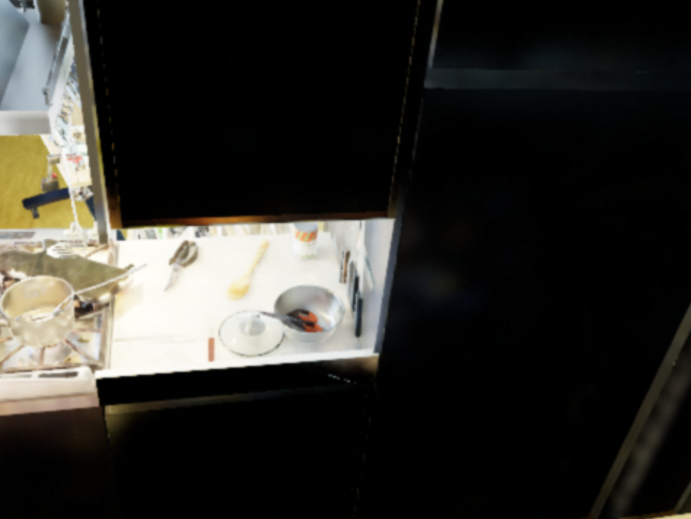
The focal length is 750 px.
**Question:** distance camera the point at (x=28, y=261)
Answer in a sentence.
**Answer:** The distance between the lens and the point at (x=28, y=261) is 2.14 m.

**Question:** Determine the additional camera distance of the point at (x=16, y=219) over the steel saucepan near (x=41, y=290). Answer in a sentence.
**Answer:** With the steel saucepan near (x=41, y=290) set to zero depth, the point at (x=16, y=219) sits at 1.83 m.

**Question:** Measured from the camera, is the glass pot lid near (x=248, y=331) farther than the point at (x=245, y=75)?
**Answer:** Yes.

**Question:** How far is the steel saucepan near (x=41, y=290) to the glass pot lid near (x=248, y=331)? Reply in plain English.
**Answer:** Straight-line distance, the steel saucepan near (x=41, y=290) to the glass pot lid near (x=248, y=331): 0.55 m.

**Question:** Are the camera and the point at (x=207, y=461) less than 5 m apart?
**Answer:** Yes.

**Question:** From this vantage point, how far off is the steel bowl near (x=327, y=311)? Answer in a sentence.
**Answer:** From the viewpoint of this photo, the steel bowl near (x=327, y=311) is 2.20 m away.

